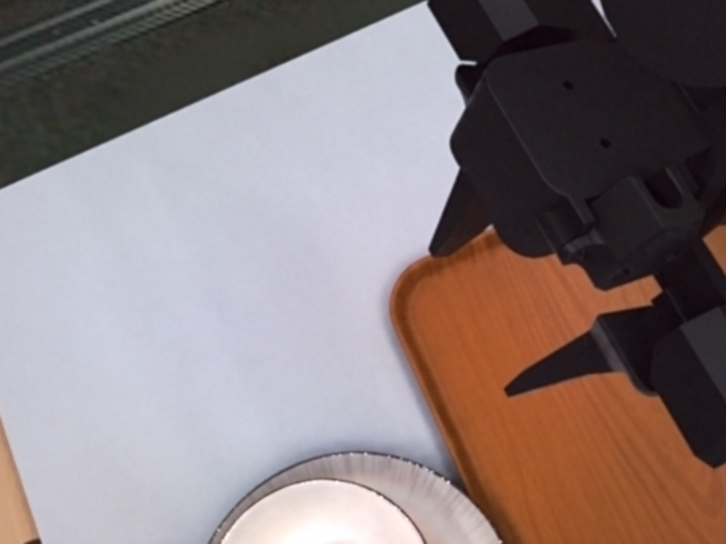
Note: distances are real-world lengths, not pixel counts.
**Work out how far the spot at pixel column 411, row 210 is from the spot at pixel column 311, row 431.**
15.3 cm

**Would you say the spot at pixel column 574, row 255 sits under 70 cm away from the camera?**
Yep

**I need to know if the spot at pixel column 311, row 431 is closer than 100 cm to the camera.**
Yep

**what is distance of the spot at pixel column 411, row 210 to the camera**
68.6 cm

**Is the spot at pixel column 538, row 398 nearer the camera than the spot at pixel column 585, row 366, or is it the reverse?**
The spot at pixel column 585, row 366

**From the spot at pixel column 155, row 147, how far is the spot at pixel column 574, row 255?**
48.7 cm

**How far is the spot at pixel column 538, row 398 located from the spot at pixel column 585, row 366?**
27.7 cm

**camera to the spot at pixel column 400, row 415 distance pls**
63.9 cm

